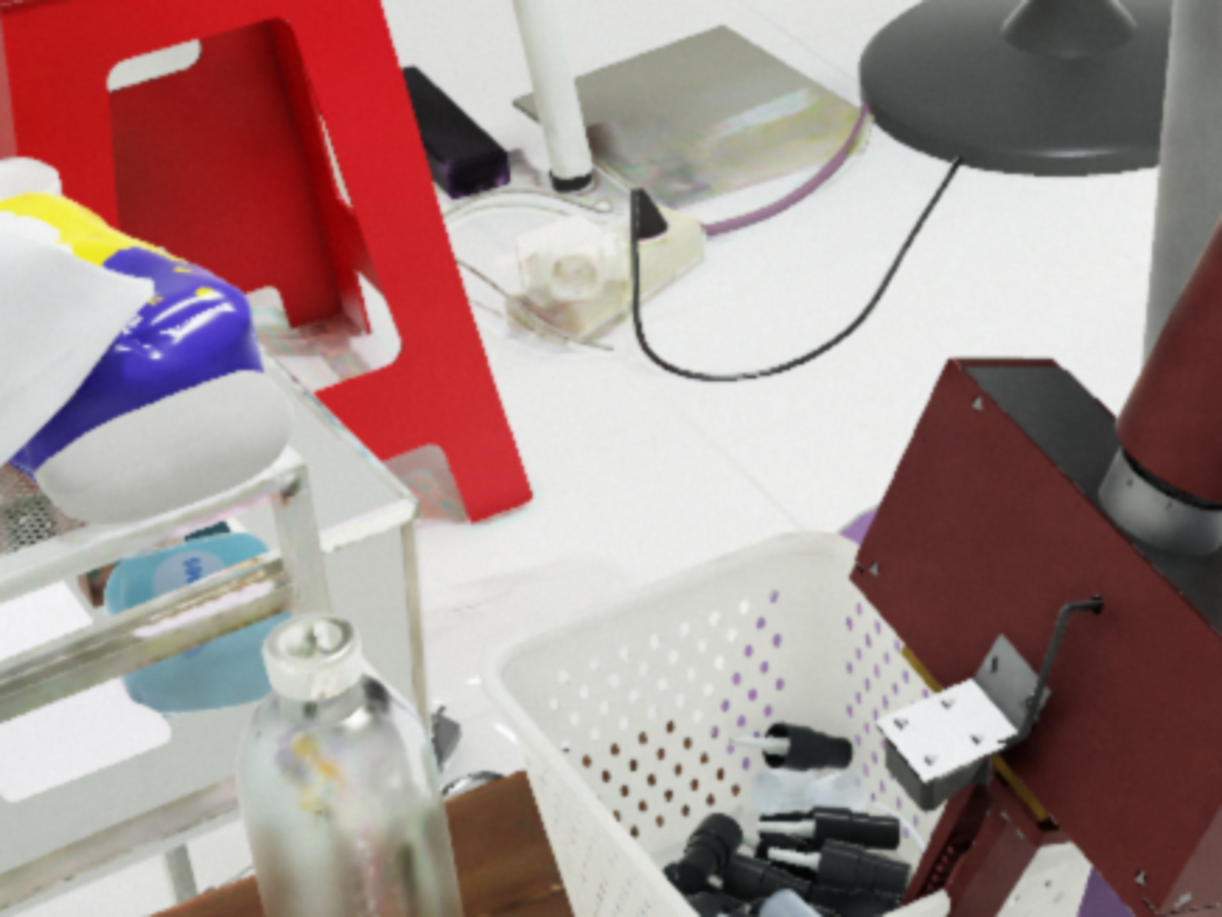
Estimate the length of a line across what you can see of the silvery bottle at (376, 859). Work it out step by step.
True size ~ 6.7 cm
Opposite edges: (257, 884), (450, 845)
Size in pixels = sqrt((450 - 257)**2 + (884 - 845)**2) = 197 px
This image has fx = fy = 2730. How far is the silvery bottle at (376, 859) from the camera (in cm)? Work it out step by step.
Distance from the camera = focal length * true size / size in pixels = 2730 * 6.7 / 197 = 92.8 cm
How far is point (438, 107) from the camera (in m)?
2.483
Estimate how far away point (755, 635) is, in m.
1.012
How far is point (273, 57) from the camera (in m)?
2.083
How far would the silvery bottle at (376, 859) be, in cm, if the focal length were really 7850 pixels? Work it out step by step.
Distance from the camera = focal length * true size / size in pixels = 7850 * 6.7 / 197 = 267.0 cm
